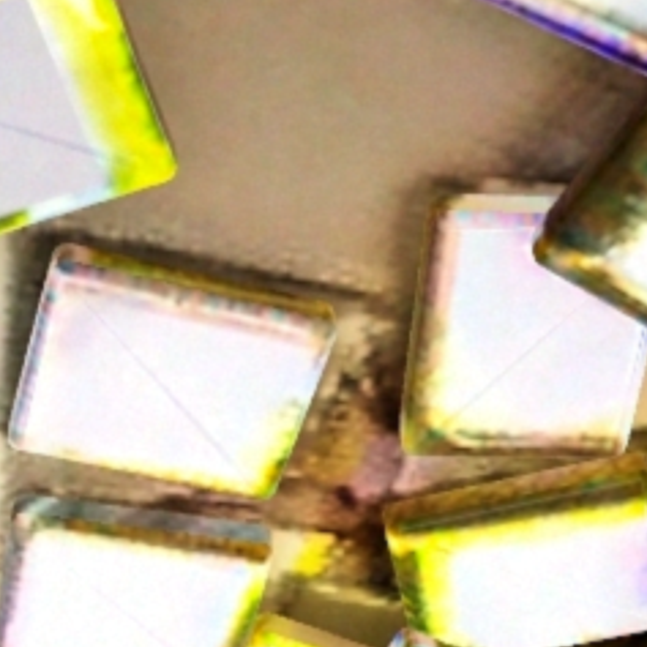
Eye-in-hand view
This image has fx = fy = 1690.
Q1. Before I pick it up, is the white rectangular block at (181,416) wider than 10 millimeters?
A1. Yes

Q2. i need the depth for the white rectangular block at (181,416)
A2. 19 centimeters

